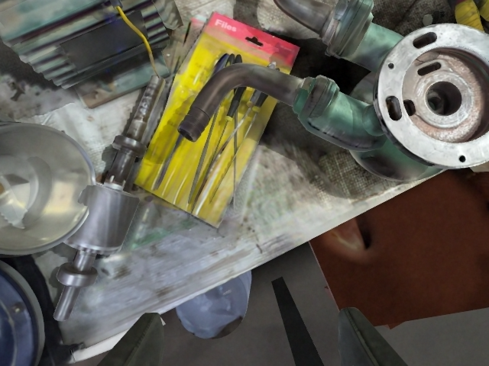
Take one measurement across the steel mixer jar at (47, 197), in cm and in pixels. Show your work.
Real span ≈ 10.1 cm
Opposite edges: (47, 126), (47, 249)
Apparent span = 249 - 126 = 123 px
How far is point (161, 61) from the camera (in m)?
0.310
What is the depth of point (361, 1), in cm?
23.3
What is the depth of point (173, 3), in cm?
24.2
